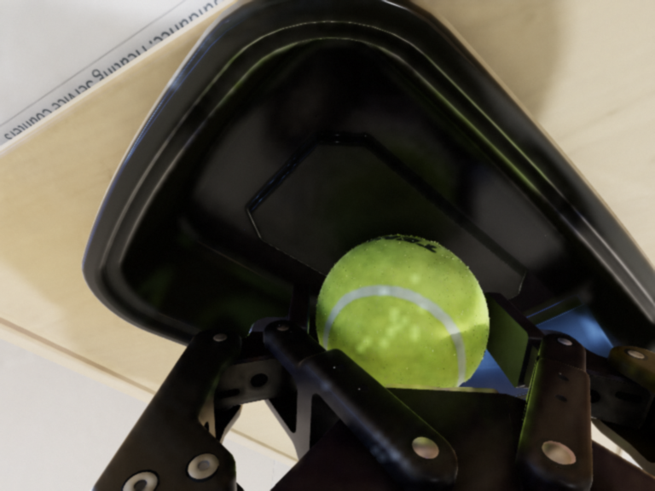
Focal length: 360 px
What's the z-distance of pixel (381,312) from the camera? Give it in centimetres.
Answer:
approx. 11.8 cm
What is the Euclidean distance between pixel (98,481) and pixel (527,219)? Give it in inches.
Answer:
approx. 6.4 in
